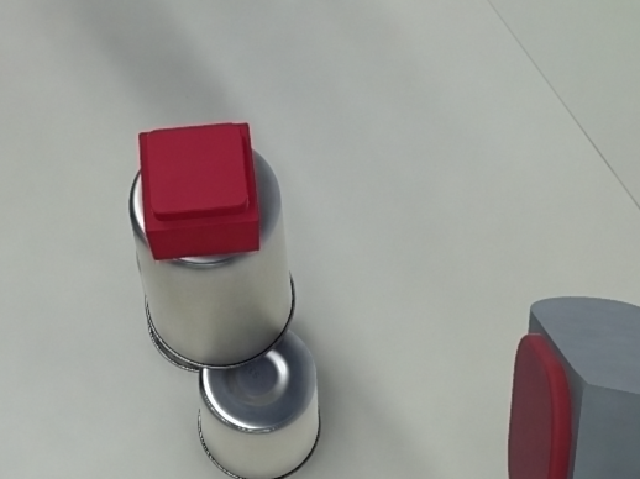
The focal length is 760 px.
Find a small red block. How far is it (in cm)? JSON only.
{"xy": [206, 175], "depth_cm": 20.6}
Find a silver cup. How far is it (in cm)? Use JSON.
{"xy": [265, 411], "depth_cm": 29.4}
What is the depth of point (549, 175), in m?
0.420
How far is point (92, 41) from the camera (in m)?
0.454
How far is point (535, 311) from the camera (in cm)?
13.1
